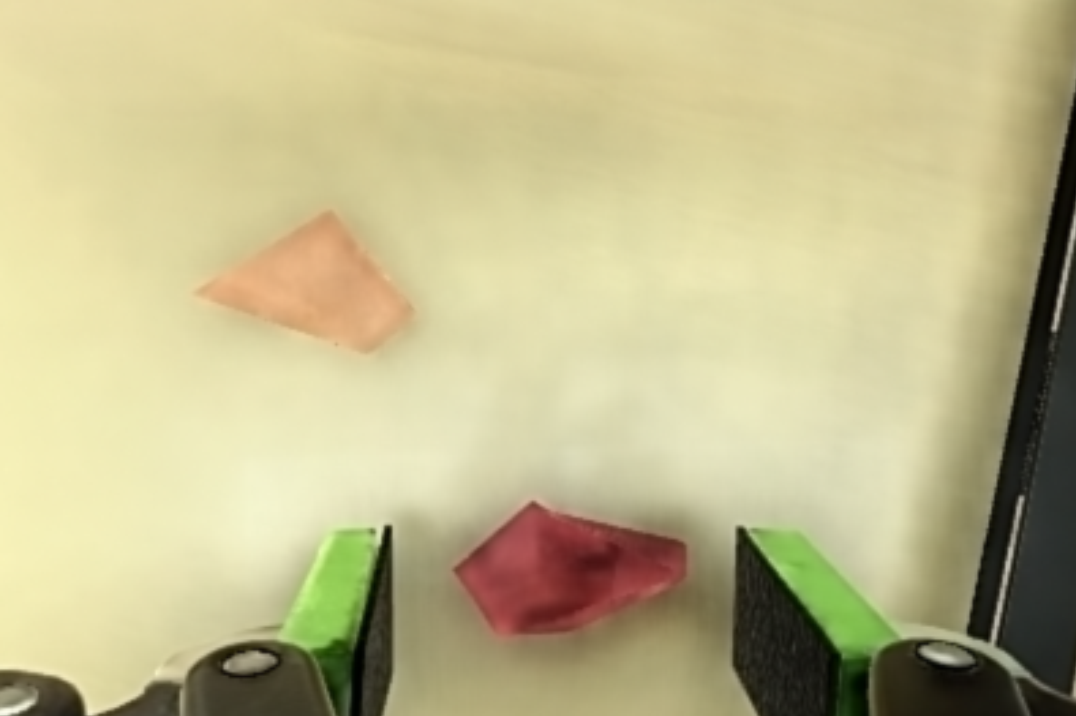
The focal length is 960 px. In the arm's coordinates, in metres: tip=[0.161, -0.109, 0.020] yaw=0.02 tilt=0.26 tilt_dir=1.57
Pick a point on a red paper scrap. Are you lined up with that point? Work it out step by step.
Red paper scrap: pixel (565, 589)
Where the gripper would land: (556, 581)
Error right in the picture ≈ 0.001 m
Error up in the picture ≈ -0.001 m
Picture right, in the arm's axes = (cos(yaw), sin(yaw)) = (cos(0.02), sin(0.02)) = (1.000, 0.020)
Picture up, in the arm's axes = (-sin(yaw), cos(yaw)) = (-0.020, 1.000)
Move = error right * picture right + error up * picture up = 0.001 * (1.000, 0.020) + (-0.001) * (-0.020, 1.000) = (0.001, -0.001) m
Target = tip + move = (0.161, -0.109) + (0.001, -0.001) = (0.162, -0.110) m
Length of the move = sqrt(0.001^2 + (-0.001)^2) = 0.001 m
Lined up (within 0.02 m)? 0.001 < 0.02, so yes
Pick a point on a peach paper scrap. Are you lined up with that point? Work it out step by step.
Peach paper scrap: pixel (347, 298)
Where the gripper would land: (556, 581)
Error right in the picture ≈ -0.035 m
Error up in the picture ≈ 0.046 m
Picture right, in the arm's axes = (cos(yaw), sin(yaw)) = (cos(0.02), sin(0.02)) = (1.000, 0.020)
Picture up, in the arm's axes = (-sin(yaw), cos(yaw)) = (-0.020, 1.000)
Move = error right * picture right + error up * picture up = -0.035 * (1.000, 0.020) + 0.046 * (-0.020, 1.000) = (-0.036, 0.045) m
Target = tip + move = (0.161, -0.109) + (-0.036, 0.045) = (0.125, -0.064) m
Length of the move = sqrt((-0.036)^2 + 0.045^2) = 0.058 m
Lined up (within 0.02 m)? 0.058 >= 0.02, so no
